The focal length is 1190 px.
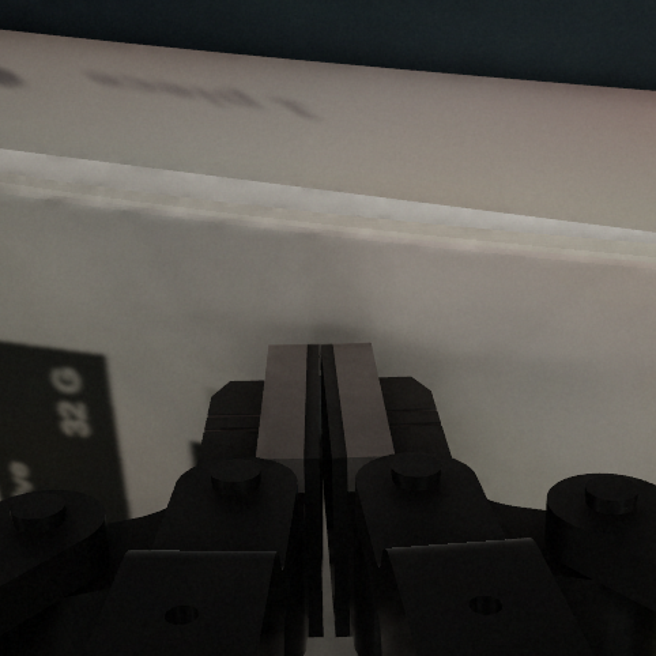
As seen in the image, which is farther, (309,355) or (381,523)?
(309,355)

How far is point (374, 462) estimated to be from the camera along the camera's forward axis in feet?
0.40

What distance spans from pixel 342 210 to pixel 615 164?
1.45 inches

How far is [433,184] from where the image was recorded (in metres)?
0.16

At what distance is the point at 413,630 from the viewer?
0.276ft

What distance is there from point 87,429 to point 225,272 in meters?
0.04

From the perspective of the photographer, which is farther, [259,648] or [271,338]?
[271,338]

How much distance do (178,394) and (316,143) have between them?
4.3 centimetres

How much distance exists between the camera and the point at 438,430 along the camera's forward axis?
0.14 m

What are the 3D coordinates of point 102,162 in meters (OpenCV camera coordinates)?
(-0.030, -0.022, 0.159)

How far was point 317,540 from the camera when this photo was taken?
127 mm

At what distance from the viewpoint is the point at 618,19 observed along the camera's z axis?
163 millimetres

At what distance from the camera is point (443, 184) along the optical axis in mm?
157

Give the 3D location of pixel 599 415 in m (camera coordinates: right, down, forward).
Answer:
(0.037, 0.012, 0.160)

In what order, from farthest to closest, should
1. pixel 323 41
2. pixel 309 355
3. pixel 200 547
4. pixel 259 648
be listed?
pixel 323 41 > pixel 309 355 > pixel 200 547 > pixel 259 648

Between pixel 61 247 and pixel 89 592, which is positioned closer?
pixel 89 592

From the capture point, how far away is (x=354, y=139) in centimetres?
16.6

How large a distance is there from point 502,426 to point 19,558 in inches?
3.18

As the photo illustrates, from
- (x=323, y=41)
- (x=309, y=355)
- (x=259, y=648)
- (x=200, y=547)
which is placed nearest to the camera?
(x=259, y=648)

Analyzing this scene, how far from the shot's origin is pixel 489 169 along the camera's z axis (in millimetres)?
158

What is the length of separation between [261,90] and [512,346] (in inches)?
2.12

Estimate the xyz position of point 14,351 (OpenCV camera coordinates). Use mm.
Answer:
(-48, 4, 183)
